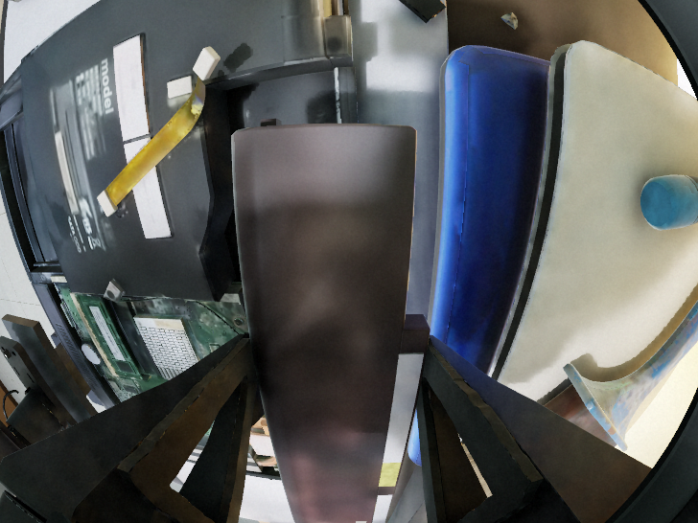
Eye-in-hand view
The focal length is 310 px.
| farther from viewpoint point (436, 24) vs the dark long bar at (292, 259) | Point (436, 24) |
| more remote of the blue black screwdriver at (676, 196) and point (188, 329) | Point (188, 329) |
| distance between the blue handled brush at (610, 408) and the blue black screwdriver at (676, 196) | 9 cm |
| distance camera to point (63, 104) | 8 cm |
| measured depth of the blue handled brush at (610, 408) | 9 cm |
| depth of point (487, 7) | 9 cm |
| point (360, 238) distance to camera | 7 cm |
